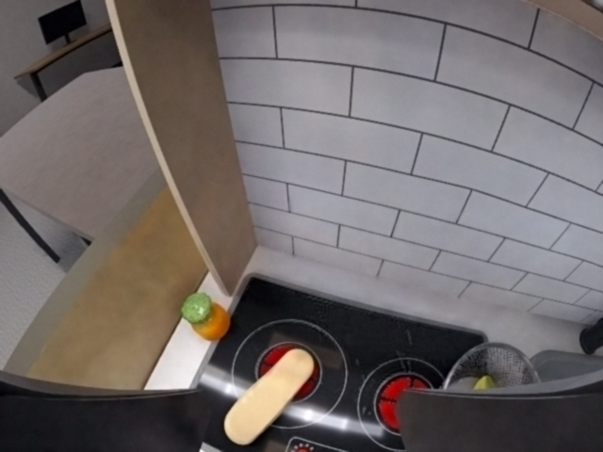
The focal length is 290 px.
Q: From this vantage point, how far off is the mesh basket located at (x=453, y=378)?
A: about 228mm
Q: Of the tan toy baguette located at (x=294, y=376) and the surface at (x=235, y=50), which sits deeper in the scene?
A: the tan toy baguette located at (x=294, y=376)
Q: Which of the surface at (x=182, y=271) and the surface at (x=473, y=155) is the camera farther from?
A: the surface at (x=182, y=271)
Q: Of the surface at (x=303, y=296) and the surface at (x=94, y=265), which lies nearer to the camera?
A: the surface at (x=94, y=265)
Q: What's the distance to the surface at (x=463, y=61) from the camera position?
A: about 128mm
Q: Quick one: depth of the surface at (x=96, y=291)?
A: about 170mm
